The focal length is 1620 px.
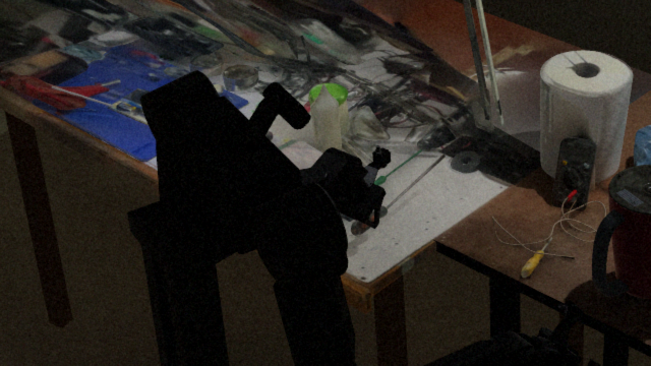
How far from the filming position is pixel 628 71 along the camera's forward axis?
10.412ft

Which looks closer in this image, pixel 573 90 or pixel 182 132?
pixel 182 132

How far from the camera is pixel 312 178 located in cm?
289.6

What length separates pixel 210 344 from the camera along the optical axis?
100.99 inches

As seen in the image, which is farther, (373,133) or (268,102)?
(373,133)

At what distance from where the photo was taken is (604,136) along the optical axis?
317.3 centimetres

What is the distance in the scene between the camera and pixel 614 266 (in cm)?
293.9

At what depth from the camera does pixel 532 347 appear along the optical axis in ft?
8.588

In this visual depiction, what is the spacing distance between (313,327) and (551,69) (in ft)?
3.378

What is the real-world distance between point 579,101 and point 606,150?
140mm

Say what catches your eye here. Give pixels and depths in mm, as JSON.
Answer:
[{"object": "white squeeze bottle", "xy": [324, 127], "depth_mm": 3359}, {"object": "red container", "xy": [628, 233], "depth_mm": 2831}, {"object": "black multimeter", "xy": [573, 183], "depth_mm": 3154}]

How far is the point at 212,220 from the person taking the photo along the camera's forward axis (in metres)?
2.495

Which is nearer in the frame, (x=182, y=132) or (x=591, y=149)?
(x=182, y=132)

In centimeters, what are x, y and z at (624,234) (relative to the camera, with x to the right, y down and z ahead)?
(52.4, 9.0, 284.1)

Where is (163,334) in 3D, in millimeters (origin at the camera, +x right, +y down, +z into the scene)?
(-264, 248, 2636)

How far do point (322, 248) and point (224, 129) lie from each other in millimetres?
297

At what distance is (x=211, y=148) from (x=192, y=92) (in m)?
0.186

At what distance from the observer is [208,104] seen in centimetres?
257.4
